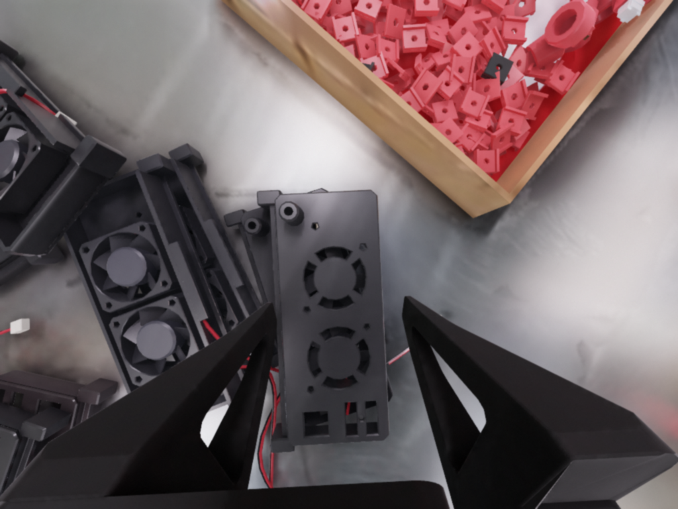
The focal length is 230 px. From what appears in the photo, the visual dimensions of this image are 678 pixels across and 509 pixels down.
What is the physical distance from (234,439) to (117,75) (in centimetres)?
22.4

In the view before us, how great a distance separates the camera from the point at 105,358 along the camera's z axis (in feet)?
0.498

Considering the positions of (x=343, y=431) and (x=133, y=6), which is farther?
(x=133, y=6)

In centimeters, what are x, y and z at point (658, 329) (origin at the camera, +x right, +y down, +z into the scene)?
(21.8, 5.1, 15.6)

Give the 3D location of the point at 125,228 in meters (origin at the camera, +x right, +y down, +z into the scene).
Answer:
(-0.114, -0.014, 0.123)

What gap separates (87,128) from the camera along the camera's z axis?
15.0 cm

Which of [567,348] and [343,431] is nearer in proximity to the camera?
[343,431]

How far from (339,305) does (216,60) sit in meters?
0.178

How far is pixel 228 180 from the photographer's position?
151 millimetres

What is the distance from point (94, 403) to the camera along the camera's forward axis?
138mm

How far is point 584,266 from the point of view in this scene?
15.5 cm

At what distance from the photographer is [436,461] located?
15.5 centimetres

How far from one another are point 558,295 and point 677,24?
199 millimetres

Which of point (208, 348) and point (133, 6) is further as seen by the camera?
point (133, 6)

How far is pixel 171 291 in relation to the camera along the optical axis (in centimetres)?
13.4

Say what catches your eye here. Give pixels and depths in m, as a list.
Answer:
- black plastic housing (293, 221): 0.110 m

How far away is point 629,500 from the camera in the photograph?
0.157 meters

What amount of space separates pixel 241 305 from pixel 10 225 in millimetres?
117
